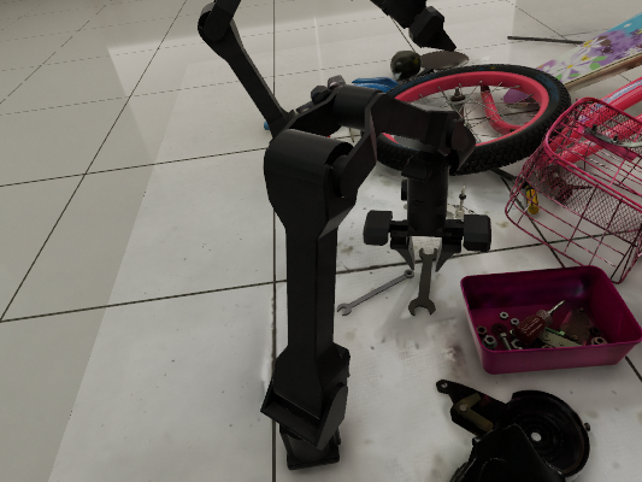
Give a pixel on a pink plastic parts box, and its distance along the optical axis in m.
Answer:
(594, 282), 0.693 m

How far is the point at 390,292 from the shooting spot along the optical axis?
31.04 inches

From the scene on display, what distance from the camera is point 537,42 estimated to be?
61.35 inches

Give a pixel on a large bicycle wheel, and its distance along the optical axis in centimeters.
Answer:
(547, 86), 106.7 centimeters

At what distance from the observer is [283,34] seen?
195.1 centimetres

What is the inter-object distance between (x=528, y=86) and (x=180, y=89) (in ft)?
3.61

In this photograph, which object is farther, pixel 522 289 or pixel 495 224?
pixel 495 224

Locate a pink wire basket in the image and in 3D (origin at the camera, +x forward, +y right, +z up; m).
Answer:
(618, 151), at (0.747, 0.480, 0.144)

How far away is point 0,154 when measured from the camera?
1382 mm

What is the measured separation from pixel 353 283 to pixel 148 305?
36.2cm

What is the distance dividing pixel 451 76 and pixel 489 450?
1020 millimetres

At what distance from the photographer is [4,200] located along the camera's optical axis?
117.8cm

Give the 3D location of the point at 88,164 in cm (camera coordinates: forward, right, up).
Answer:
(127.2, -61.8, 20.3)

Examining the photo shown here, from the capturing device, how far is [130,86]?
5.548 ft

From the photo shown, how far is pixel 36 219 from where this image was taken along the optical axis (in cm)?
109.3

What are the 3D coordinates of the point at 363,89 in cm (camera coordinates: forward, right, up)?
(43.7, 3.9, 14.0)

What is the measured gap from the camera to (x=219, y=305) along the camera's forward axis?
81.5 centimetres

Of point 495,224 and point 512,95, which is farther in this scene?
point 512,95

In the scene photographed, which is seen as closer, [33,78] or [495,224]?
[495,224]

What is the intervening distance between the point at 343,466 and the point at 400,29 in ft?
5.54

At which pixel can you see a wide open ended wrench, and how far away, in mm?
[424, 275], 801 mm
